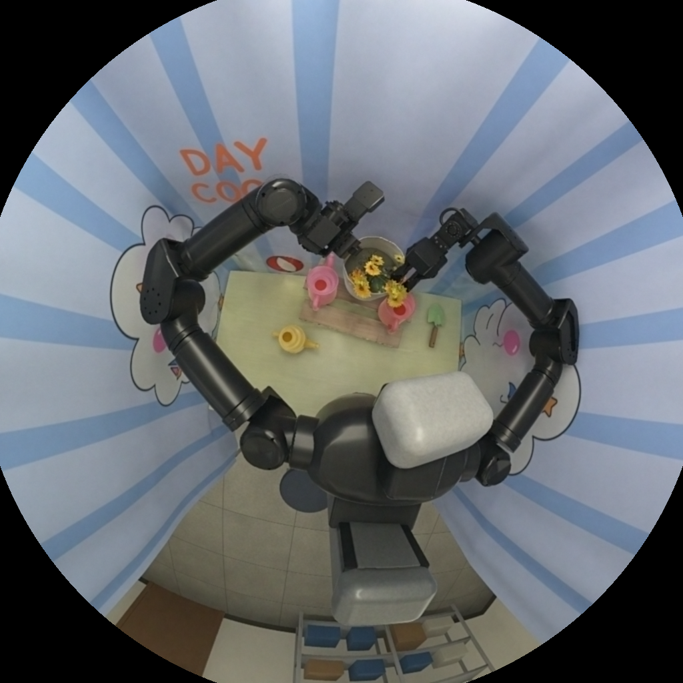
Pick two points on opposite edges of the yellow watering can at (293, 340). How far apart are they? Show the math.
Physical size ≈ 9.3 cm
Opposite edges: (285, 350), (303, 331)
Size in the image = √((303 − 285)² + (350 − 331)²) = 26 px
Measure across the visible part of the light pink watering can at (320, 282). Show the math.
Physical size ≈ 9.7 cm
Opposite edges: (307, 285), (338, 279)
Size in the image = √((338 − 307)² + (285 − 279)²) = 32 px
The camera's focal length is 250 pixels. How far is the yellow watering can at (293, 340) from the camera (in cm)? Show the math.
Distance from the camera = focal length × physical size ÷ size in the image = 250 × 9.3 ÷ 26 = 89.4 cm
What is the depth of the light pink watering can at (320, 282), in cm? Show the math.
Distance from the camera = focal length × physical size ÷ size in the image = 250 × 9.7 ÷ 32 = 75.8 cm
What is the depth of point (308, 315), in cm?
94.5
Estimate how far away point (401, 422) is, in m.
0.264
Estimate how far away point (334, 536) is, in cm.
38.0
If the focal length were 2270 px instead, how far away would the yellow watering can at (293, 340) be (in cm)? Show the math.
Distance from the camera = focal length × physical size ÷ size in the image = 2270 × 9.3 ÷ 26 = 812.0 cm
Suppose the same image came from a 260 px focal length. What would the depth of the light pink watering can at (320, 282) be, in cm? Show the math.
Distance from the camera = focal length × physical size ÷ size in the image = 260 × 9.7 ÷ 32 = 78.8 cm
